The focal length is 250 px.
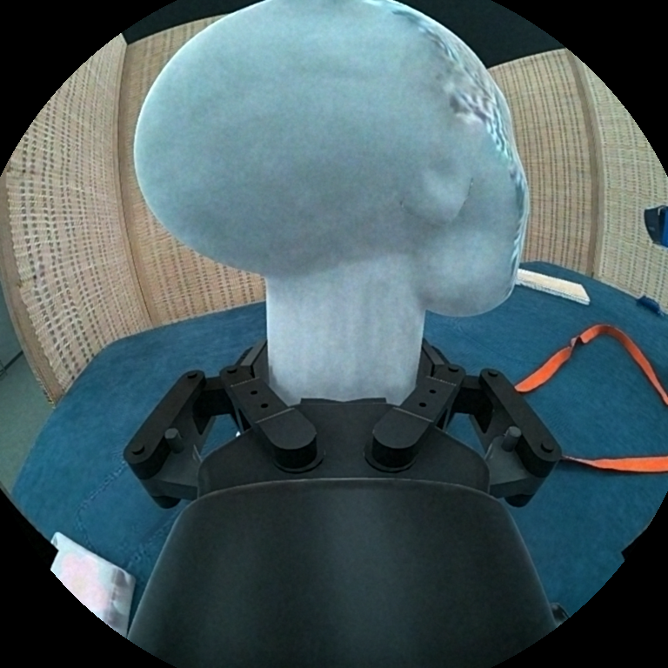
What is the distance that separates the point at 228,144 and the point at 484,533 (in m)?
0.088

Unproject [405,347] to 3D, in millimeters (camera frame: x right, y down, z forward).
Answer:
(30, 6, 104)

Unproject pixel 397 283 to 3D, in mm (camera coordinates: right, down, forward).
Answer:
(23, -18, 90)

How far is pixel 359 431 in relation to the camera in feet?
0.236

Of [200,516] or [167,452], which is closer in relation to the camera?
[200,516]

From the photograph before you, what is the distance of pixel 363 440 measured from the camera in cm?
6.8

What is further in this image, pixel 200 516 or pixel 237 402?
pixel 237 402

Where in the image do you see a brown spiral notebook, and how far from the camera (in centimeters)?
(543,280), 46.6 centimeters

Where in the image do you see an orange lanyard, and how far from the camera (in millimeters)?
(556, 361), 207 millimeters

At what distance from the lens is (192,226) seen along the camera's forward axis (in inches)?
2.68

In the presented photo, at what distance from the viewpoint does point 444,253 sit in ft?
0.270

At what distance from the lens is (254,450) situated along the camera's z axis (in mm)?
64

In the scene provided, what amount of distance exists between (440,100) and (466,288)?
67 millimetres

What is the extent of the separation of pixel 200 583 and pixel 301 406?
0.070m

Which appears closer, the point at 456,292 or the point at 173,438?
the point at 173,438

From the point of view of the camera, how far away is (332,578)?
16 millimetres

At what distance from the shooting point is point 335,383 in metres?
0.102

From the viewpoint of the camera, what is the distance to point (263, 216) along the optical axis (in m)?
0.063
